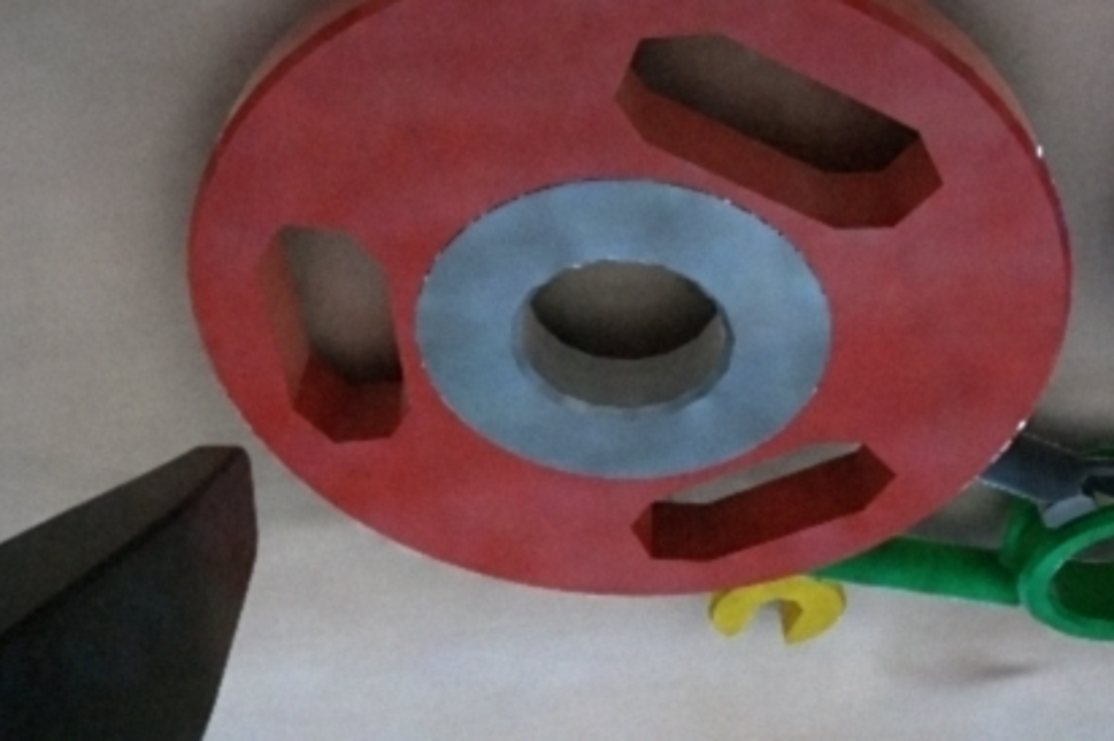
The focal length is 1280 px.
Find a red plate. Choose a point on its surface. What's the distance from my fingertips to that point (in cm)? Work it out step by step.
Where the fingertips would meet: at (735, 512), depth ≈ 10.8 cm
Red plate: at (506, 98), depth ≈ 12.2 cm
Ahead = object depth - fingertip depth = 12.2 - 10.8 = 1.4 cm
Right of the fingertips ≈ -2.0 cm
Down from the fingertips ≈ -3.6 cm
Distance = √(ahead² + right² + down²) = √(1.4² + (-2.0)² + (-3.6)²) = 4.3 cm
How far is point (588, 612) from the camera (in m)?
0.204
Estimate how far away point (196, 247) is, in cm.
13.6
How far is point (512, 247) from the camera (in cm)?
13.3
